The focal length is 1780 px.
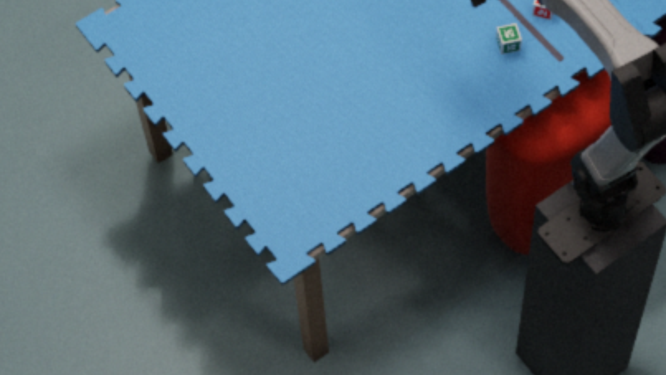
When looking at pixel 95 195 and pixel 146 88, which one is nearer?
pixel 146 88

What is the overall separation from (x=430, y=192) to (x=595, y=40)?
106.2 cm

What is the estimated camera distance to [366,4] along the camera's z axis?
2905 mm

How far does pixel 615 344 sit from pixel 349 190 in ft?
1.80

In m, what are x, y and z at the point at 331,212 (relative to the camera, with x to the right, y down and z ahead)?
(-0.003, 0.038, 2.730)

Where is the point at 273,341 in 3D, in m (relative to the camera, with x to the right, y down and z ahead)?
(-0.105, 0.273, 3.163)

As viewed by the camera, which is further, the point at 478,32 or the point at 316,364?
the point at 316,364

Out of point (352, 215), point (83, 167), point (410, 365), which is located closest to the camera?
point (352, 215)

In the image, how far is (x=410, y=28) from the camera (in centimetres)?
287.9

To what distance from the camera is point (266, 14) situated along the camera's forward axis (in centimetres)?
290.3

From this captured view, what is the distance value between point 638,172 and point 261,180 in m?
0.58

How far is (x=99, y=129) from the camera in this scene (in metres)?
3.38

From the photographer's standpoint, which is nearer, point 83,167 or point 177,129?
point 177,129

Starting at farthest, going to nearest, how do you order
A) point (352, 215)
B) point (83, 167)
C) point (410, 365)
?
point (83, 167), point (410, 365), point (352, 215)

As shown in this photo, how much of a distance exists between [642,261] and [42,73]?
132.2 centimetres

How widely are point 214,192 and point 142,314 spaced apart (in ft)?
1.69

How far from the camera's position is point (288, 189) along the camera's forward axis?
9.026 ft

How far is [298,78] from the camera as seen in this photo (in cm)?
284.3

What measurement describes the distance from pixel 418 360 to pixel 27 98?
3.014 ft

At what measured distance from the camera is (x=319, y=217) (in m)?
2.73

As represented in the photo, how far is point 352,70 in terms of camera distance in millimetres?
2847

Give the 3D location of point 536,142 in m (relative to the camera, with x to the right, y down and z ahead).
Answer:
(0.329, -0.072, 2.867)

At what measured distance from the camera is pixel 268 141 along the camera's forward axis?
2.79m
